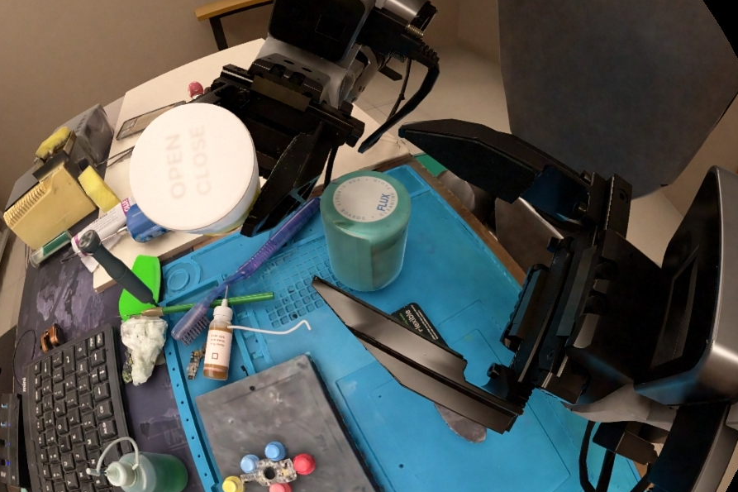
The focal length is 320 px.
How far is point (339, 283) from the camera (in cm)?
26.4
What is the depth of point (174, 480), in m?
0.164
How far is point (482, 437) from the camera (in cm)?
17.9
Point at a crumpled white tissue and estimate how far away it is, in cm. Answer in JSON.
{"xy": [146, 341], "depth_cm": 22.0}
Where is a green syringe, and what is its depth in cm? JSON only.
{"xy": [58, 240], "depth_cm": 32.1}
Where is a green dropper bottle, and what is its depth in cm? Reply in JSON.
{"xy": [161, 468], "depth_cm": 15.6}
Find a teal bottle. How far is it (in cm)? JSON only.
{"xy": [379, 223], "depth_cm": 19.3}
